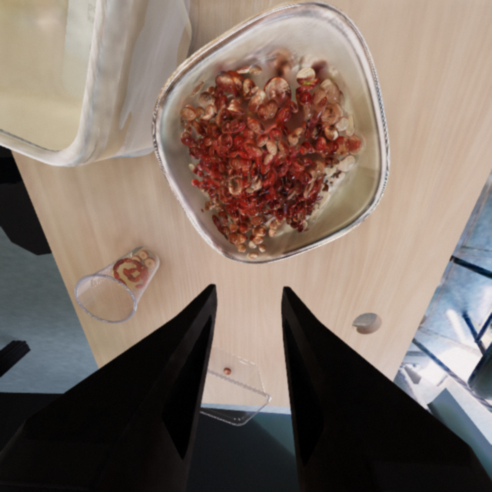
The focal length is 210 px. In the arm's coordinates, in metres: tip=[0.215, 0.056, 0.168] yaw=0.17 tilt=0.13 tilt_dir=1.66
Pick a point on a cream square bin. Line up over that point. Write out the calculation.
Cream square bin: pixel (111, 33)
Going straight down, the gripper lands at: (251, 228)
Gap right in the image ≈ -0.074 m
Gap up in the image ≈ 0.120 m
Image right, in the arm's axes = (cos(yaw), sin(yaw)) = (cos(0.17), sin(0.17)) = (0.986, 0.169)
Image up, in the arm's axes = (-sin(yaw), cos(yaw)) = (-0.169, 0.986)
Move = gap right * image right + gap up * image up = -0.074 * (0.986, 0.169) + 0.120 * (-0.169, 0.986) = (-0.093, 0.106) m
New position = tip + move = (0.215, 0.056) + (-0.093, 0.106) = (0.122, 0.162) m
Length of the move = sqrt((-0.093)^2 + 0.106^2) = 0.141 m
Lined up already (within 0.02 m)? 0.141 >= 0.02, so no
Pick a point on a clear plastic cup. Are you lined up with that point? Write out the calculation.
Clear plastic cup: pixel (114, 286)
Going straight down, the gripper lands at: (251, 228)
Gap right in the image ≈ -0.184 m
Gap up in the image ≈ -0.105 m
Image right, in the arm's axes = (cos(yaw), sin(yaw)) = (cos(0.17), sin(0.17)) = (0.986, 0.169)
Image up, in the arm's axes = (-sin(yaw), cos(yaw)) = (-0.169, 0.986)
Move = gap right * image right + gap up * image up = -0.184 * (0.986, 0.169) + (-0.105) * (-0.169, 0.986) = (-0.164, -0.135) m
New position = tip + move = (0.215, 0.056) + (-0.164, -0.135) = (0.051, -0.079) m
Length of the move = sqrt((-0.164)^2 + (-0.135)^2) = 0.212 m
Lined up (within 0.02 m)? 0.212 >= 0.02, so no
